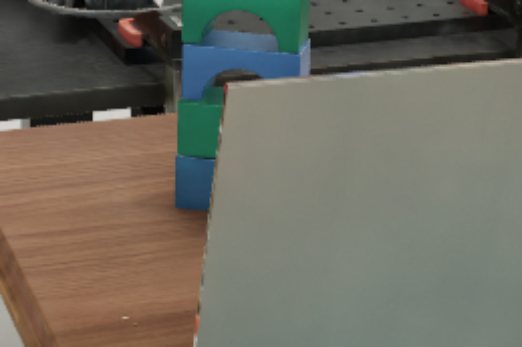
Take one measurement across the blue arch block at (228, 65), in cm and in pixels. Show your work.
Actual size ≈ 6.4 cm
Opposite edges: (181, 65), (310, 65)
Apparent size = 310 - 181 = 129 px
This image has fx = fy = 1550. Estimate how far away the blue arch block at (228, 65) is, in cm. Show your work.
Distance from the camera = focal length * actual size / apparent size = 1550 * 6.4 / 129 = 76.9 cm
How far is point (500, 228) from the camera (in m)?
0.572
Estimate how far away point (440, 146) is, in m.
0.542
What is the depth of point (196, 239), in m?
0.758
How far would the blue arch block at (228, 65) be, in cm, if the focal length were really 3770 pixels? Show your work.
Distance from the camera = focal length * actual size / apparent size = 3770 * 6.4 / 129 = 187.0 cm
